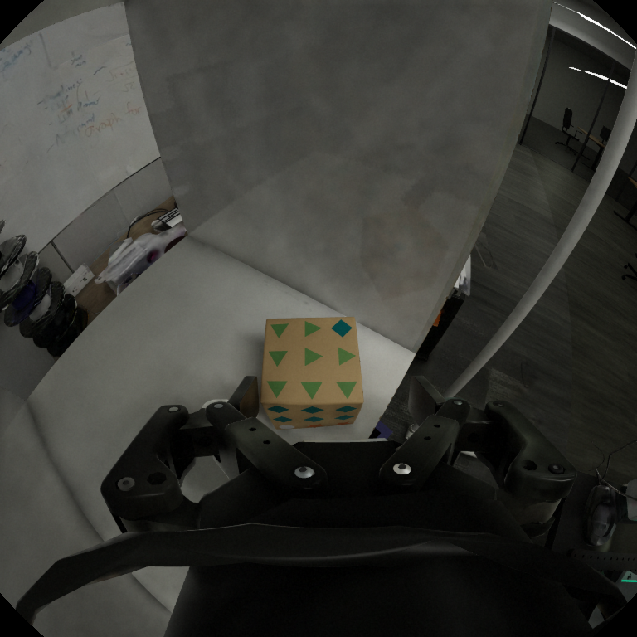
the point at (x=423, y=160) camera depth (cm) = 12
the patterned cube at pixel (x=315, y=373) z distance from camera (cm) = 16
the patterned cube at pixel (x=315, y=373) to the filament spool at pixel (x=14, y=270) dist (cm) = 81
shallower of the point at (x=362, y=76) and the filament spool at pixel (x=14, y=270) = point at (x=362, y=76)
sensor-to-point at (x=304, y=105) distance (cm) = 13
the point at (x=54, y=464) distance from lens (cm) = 16
